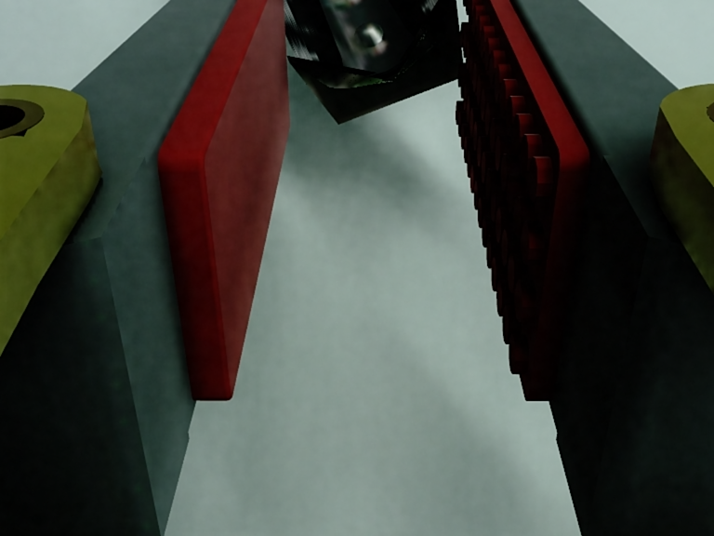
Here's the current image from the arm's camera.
Operator: I'd like the distance from the camera to pixel <495, 73>. [millimeters] Format: JSON
Robot: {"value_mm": 75}
Operator: distance camera pixel <376, 446>
[millimeters] Format: JSON
Robot: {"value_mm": 110}
Operator: I want the one farther from the camera, pixel <323, 194> or pixel <506, 81>. Format: JSON
Robot: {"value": "pixel <323, 194>"}
Operator: Need depth of pixel <436, 367> from the camera. [millimeters] Format: JSON
Robot: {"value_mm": 115}
